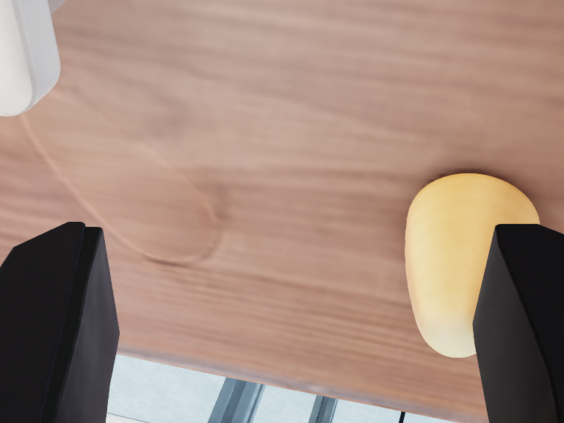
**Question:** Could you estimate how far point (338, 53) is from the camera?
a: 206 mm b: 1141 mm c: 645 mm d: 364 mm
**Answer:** a: 206 mm

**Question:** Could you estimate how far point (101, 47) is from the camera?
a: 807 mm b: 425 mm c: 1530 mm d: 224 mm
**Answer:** d: 224 mm

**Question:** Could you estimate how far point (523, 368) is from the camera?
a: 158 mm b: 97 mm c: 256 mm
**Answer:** b: 97 mm

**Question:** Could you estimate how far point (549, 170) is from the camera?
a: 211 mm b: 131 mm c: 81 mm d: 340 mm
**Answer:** a: 211 mm

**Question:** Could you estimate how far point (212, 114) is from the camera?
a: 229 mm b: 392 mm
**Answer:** a: 229 mm

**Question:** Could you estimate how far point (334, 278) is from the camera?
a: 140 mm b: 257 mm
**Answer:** b: 257 mm

